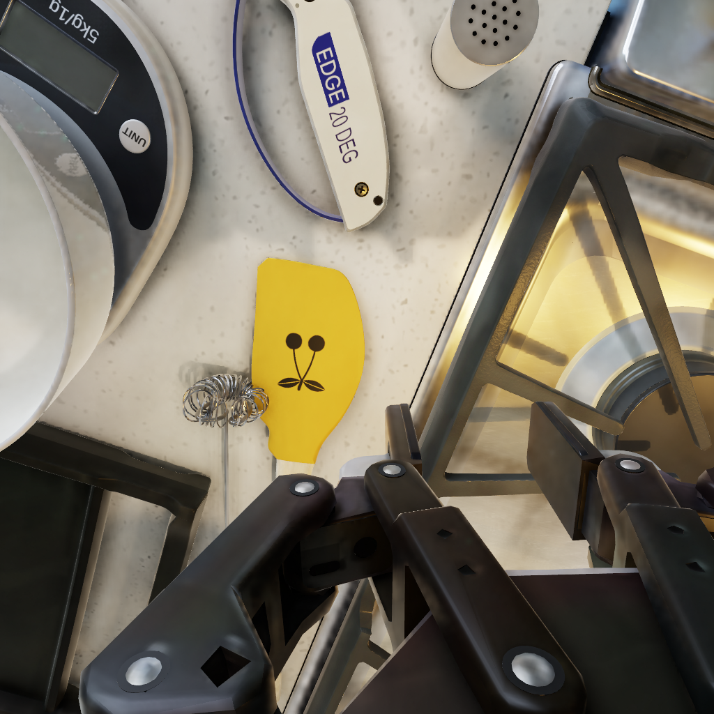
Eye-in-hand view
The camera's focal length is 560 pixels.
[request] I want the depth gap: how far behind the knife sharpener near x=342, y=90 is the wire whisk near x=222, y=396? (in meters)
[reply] 0.043 metres
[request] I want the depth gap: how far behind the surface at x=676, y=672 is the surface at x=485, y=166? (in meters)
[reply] 0.210 metres
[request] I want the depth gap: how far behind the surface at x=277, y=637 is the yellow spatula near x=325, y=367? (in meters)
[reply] 0.211 metres
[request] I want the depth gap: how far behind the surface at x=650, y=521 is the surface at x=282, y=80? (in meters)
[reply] 0.180 metres
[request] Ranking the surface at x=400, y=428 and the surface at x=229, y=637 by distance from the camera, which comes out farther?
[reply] the surface at x=400, y=428
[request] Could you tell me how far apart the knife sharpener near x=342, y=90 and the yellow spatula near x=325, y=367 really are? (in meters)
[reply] 0.139 metres
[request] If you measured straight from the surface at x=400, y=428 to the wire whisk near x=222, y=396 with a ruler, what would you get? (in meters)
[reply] 0.180 metres
